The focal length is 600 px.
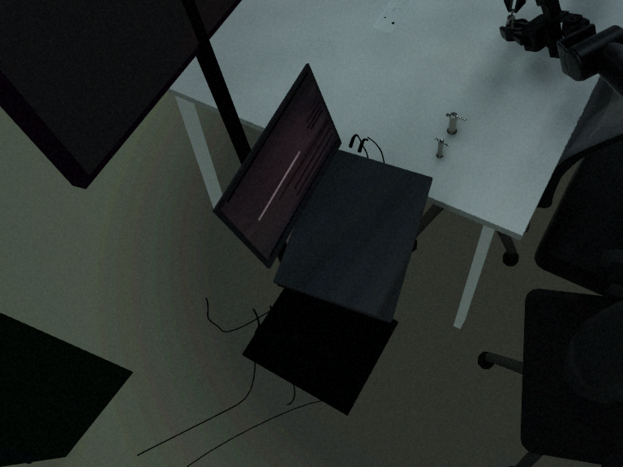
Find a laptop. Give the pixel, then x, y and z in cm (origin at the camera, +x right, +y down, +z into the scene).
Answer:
[324,206], at (2.9, -5.8, 129.2)

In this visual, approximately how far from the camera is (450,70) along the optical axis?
5.393 feet

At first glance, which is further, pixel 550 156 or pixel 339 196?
pixel 550 156

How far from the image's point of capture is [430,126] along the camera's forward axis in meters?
1.57

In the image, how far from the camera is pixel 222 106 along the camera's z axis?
1.02 meters

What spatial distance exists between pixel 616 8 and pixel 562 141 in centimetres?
48.5

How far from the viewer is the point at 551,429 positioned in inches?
58.52

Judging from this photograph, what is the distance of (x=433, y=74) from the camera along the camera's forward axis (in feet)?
5.40

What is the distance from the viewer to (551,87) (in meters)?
1.57

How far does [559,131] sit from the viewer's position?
59.40 inches

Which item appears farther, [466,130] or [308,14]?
[308,14]

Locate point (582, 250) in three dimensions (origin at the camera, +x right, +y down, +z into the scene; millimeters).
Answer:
(851, 55, 1896)

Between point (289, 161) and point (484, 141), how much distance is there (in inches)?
23.29

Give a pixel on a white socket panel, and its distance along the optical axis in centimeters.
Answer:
(384, 23), 175.2 centimeters

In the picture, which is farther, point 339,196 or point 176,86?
point 176,86

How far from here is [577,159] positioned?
148.9cm

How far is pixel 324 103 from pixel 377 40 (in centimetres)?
58.3

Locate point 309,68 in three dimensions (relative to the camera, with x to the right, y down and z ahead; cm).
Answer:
(-0.4, -32.1, 117.1)

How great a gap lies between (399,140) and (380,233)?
1.295 ft
